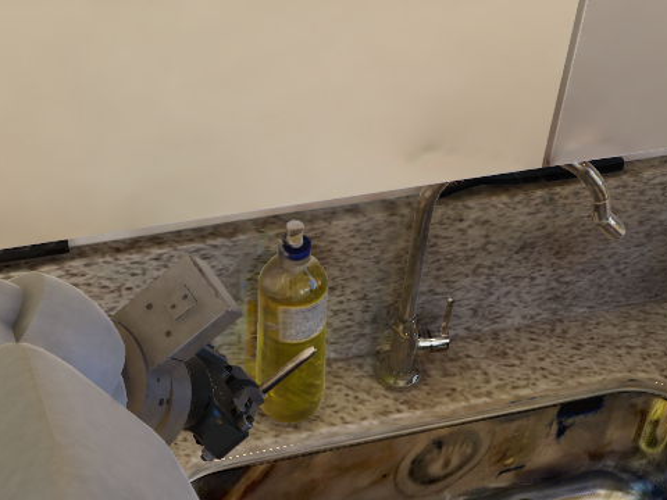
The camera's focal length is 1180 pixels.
1. what depth is the steel tap lever at pixel [425, 338] at
Answer in a sentence.
In camera coordinates, the steel tap lever at pixel [425, 338] has a depth of 1118 mm.
2. What's the distance to pixel [559, 413] from the camera position? Answer in a sentence.
From where the picture was taken, pixel [559, 413] is about 1177 mm away.
3. Camera distance of pixel [299, 479]? Answer in a sentence.
The camera sees pixel [299, 479] at a depth of 1137 mm.
4. At what distance from the camera does pixel [442, 461] appear? Answer in a sentence.
By my estimate, pixel [442, 461] is 1181 mm from the camera.
5. Determine the distance from pixel [161, 411] to the steel tap lever at pixel [425, 338]. Answer in a sentence.
A string stretched from pixel [161, 411] to the steel tap lever at pixel [425, 338] would measure 514 mm.
6. Is pixel [161, 411] nearer to the camera than pixel [513, 211], or the other way round? Answer in a sentence.
Comparing how far pixel [513, 211] and pixel [161, 411] are from the camera, the nearer is pixel [161, 411].
7. how far is it pixel [442, 461] to pixel [559, 413]
Answer in a sentence.
Pixel [559, 413] lies at a distance from pixel [442, 461] of about 125 mm.
8. Give me the direct distance from pixel [299, 479] to pixel [513, 211]. Answer in a sentence.
The Euclidean distance from pixel [299, 479] to pixel [513, 211] measures 327 mm.
